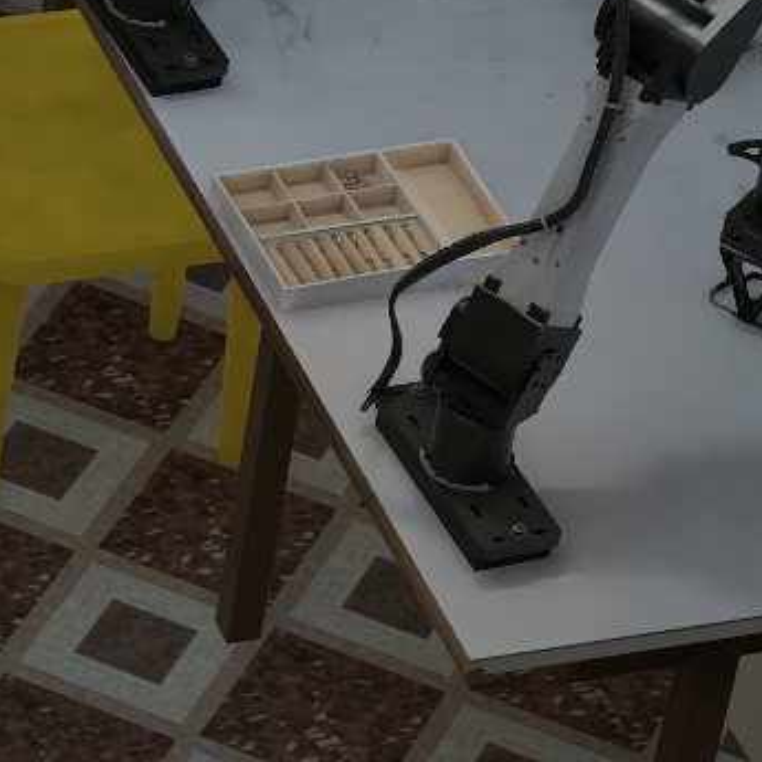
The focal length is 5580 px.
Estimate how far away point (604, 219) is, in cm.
415.5
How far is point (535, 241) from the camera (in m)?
4.156
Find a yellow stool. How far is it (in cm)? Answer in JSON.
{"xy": [23, 138], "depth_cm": 522.0}
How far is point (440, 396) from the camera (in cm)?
421.0
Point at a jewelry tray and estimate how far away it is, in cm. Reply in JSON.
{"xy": [288, 270], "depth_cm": 441.9}
